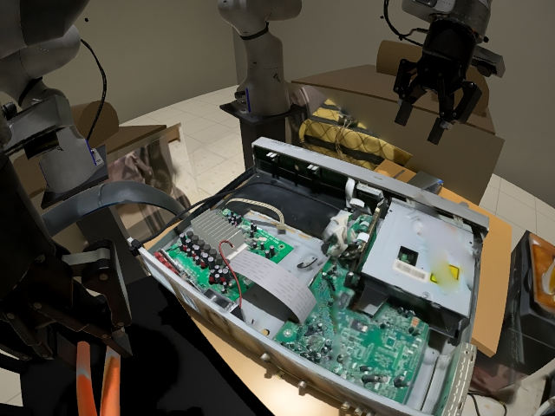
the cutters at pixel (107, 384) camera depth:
0.138 m
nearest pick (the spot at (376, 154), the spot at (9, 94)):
The spot at (9, 94)
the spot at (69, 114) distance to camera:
0.148 m
